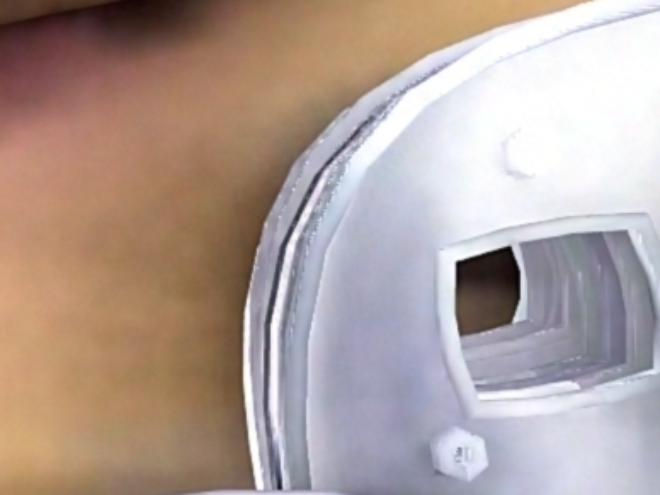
How distant is point (223, 364) from point (228, 108)?
[a] 1.4 in
[b] 0.7 in
a
Between point (371, 244) and point (264, 189), which is further from where the shot was taken?
[a] point (264, 189)
[b] point (371, 244)
a
Range to point (475, 373)?
[a] 10.9 in
[b] 7.2 in
b
Which is the more distant of point (463, 449) and point (558, 283)?
[a] point (463, 449)
[b] point (558, 283)
b
Estimate the distance between the camera and point (228, 108).
[a] 16.1 in
[b] 32.0 in
[c] 8.1 in
[d] 4.0 in
c
depth from camera for point (223, 364)
[a] 8.1 in
[b] 17.7 in
a
